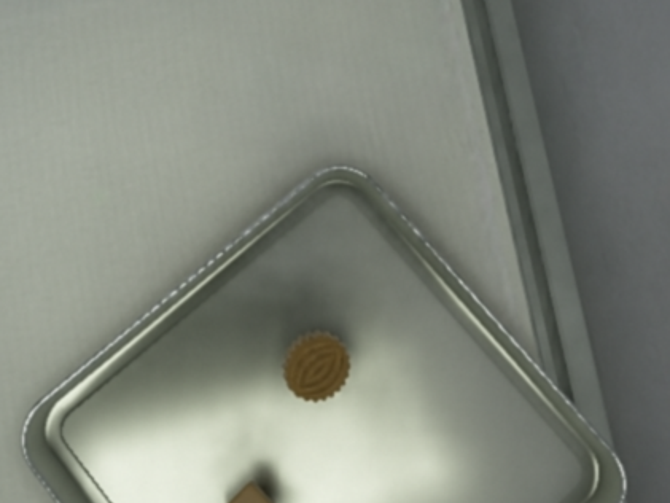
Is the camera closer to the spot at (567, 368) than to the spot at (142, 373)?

No.

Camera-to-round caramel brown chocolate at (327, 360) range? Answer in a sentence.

The camera sees the round caramel brown chocolate at (327, 360) at a depth of 20.4 cm.

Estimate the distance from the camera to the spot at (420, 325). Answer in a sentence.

The spot at (420, 325) is at a depth of 23.2 cm.

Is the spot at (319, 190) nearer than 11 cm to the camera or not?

No.

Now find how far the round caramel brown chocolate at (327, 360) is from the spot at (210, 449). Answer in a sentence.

The spot at (210, 449) and the round caramel brown chocolate at (327, 360) are 6.6 cm apart.

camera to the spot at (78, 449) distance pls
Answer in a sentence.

By my estimate, the spot at (78, 449) is 21.4 cm from the camera.

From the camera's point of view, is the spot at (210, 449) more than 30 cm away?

No.

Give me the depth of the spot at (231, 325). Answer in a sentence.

The distance from the camera to the spot at (231, 325) is 22.6 cm.

